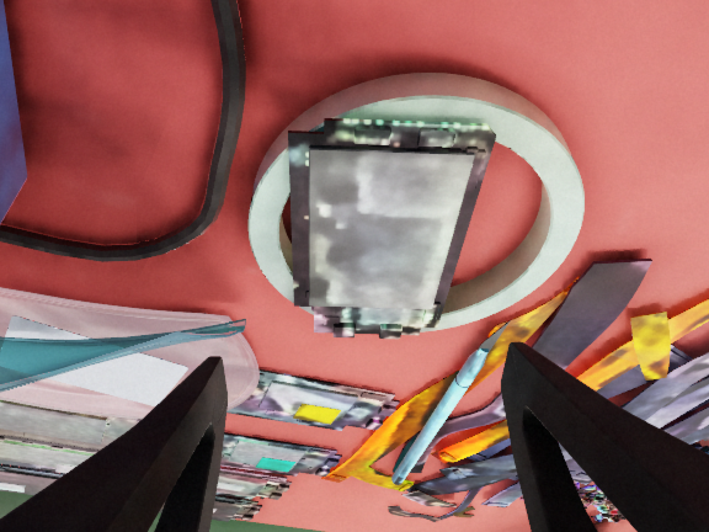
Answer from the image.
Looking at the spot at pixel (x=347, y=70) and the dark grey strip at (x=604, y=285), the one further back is the dark grey strip at (x=604, y=285).
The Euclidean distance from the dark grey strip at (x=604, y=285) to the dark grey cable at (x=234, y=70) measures 147 mm.
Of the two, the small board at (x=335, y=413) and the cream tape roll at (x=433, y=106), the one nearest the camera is the cream tape roll.
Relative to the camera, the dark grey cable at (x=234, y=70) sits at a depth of 131 mm.
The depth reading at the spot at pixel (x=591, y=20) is 131 mm.
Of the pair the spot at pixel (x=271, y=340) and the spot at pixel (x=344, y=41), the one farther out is the spot at pixel (x=271, y=340).
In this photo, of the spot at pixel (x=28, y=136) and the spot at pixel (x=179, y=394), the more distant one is the spot at pixel (x=28, y=136).
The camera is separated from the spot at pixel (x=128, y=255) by 182 mm.
